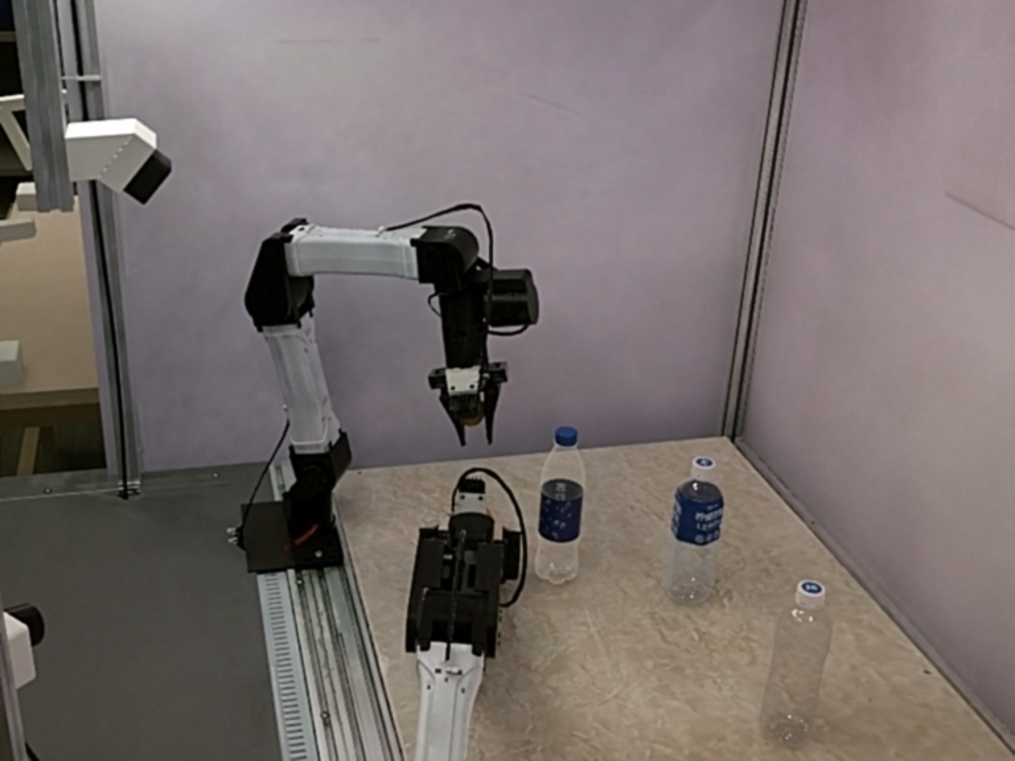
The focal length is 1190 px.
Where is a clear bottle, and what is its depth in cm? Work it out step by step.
Position in the image: (698, 535)
Edge pixels: (670, 535), (718, 541)
Apparent span = sqrt((718 - 670)**2 + (541 - 535)**2) = 48 px
Physical span ~ 6.5 cm
Distance from the camera = focal length * physical span / apparent span = 1190 * 6.5 / 48 = 161.1 cm
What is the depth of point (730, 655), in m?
1.54
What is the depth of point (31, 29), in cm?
100.3
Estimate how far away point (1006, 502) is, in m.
1.45
